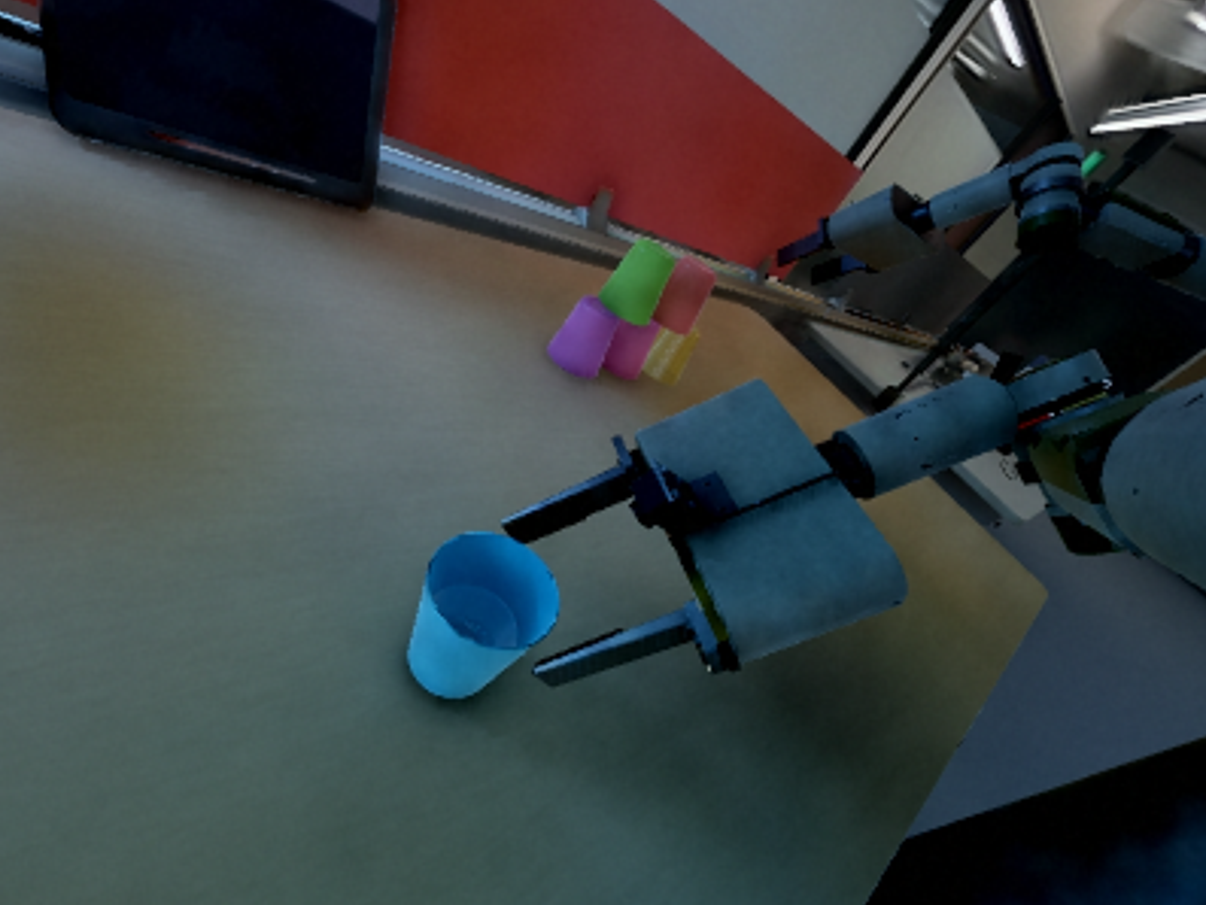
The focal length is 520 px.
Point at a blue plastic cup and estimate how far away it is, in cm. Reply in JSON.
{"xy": [490, 578], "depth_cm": 32.7}
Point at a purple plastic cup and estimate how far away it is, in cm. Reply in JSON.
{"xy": [587, 341], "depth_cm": 64.8}
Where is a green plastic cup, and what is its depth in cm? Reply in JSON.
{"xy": [636, 271], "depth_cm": 62.4}
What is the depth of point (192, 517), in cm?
31.6
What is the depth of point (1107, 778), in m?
0.404
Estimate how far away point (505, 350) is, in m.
0.633
